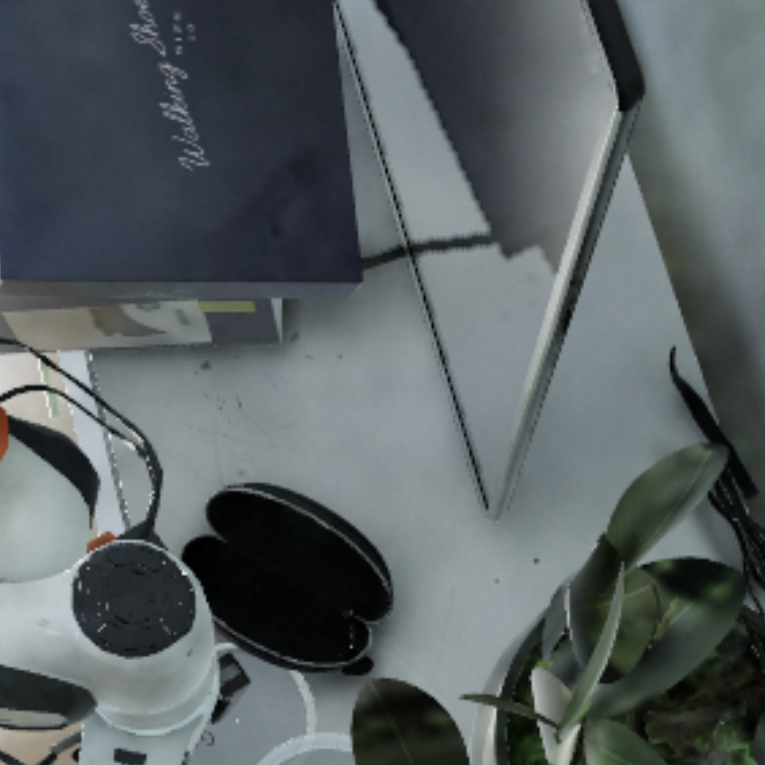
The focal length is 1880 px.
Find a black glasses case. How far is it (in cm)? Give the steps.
Pixel: (297, 565)
Endpoints: (201, 536), (375, 623)
Size in the image = √((375 − 201)² + (623 − 536)²) = 195 px
Real size ≈ 14.9 cm
Distance from the camera = focal length × real size / size in the image = 1880 × 14.9 / 195 = 143.7 cm
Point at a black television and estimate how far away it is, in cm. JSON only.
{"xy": [492, 1], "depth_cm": 103.9}
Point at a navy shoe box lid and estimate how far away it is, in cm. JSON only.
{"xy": [109, 1], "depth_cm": 138.7}
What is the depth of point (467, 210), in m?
1.226
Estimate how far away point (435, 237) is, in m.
1.353
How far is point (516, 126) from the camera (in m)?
1.052
